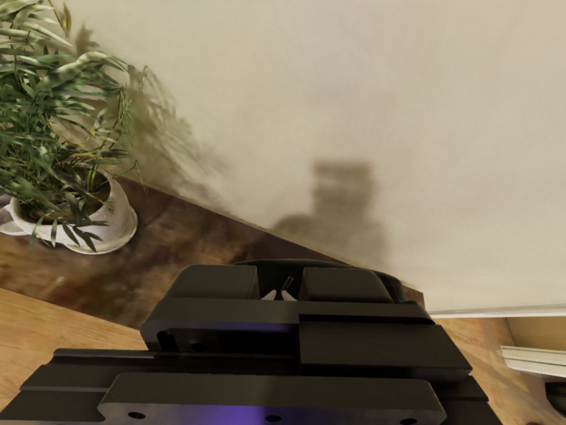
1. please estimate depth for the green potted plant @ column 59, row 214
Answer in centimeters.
38.0 centimetres
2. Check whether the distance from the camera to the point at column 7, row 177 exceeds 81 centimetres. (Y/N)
N
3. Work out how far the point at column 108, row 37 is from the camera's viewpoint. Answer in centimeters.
29.9 centimetres
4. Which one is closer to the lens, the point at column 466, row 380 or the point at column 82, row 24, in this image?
The point at column 466, row 380
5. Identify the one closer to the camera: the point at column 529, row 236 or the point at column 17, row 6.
The point at column 17, row 6
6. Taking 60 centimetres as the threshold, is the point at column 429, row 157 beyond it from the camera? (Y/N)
N
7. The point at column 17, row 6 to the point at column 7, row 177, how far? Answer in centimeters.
26.5 centimetres
